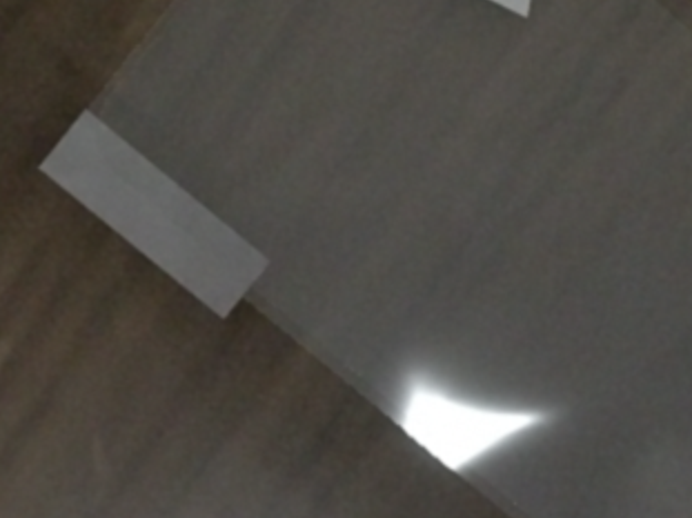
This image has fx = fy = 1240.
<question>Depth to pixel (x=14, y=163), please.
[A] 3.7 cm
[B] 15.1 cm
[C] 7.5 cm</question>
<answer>B</answer>
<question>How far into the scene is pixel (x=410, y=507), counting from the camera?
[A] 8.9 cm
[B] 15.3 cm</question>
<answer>B</answer>
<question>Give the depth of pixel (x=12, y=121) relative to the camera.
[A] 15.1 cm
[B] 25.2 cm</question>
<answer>A</answer>
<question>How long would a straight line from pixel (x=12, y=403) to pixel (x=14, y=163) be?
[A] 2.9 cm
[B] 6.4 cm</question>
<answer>A</answer>
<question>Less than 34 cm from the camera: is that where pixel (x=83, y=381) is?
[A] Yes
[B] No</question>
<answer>A</answer>
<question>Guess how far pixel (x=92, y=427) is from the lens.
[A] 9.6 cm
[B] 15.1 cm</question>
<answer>B</answer>
